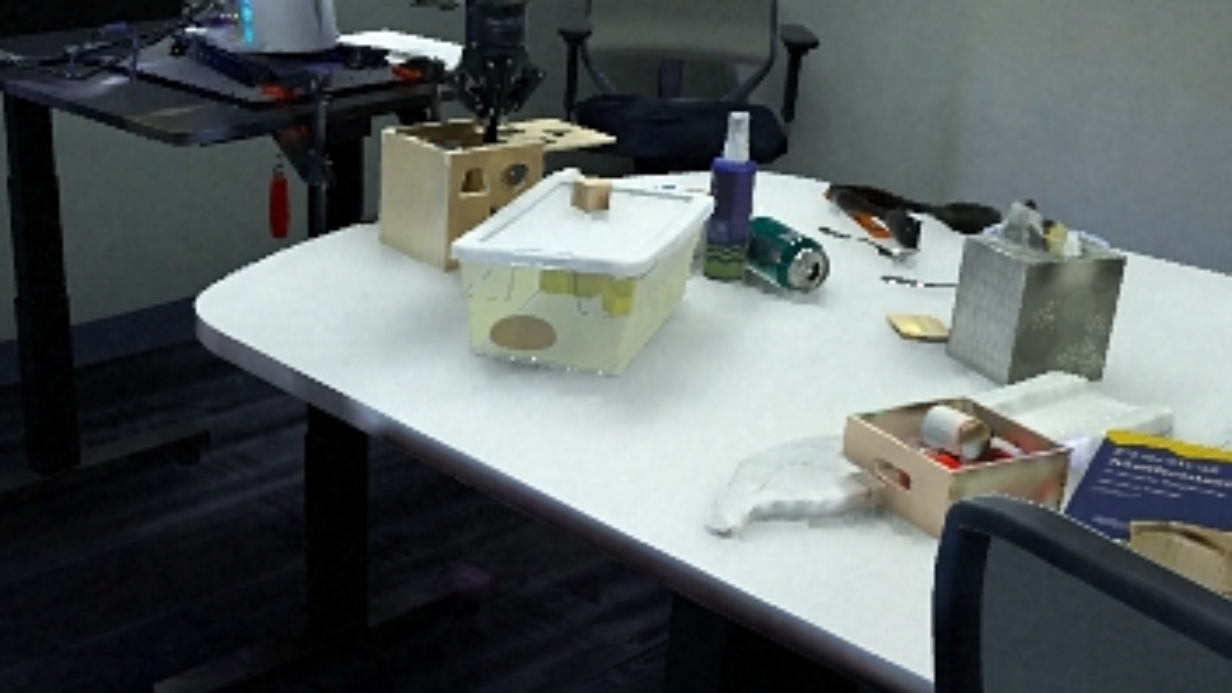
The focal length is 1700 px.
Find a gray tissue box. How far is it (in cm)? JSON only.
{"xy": [1037, 299], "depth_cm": 166.2}
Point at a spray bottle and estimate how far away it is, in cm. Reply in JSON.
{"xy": [719, 257], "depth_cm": 198.0}
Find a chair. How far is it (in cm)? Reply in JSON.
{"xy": [691, 145], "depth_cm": 385.5}
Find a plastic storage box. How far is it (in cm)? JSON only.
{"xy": [603, 316], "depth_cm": 165.7}
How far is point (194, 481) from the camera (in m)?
3.24
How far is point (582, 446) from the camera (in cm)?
152.8
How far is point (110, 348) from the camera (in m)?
3.82
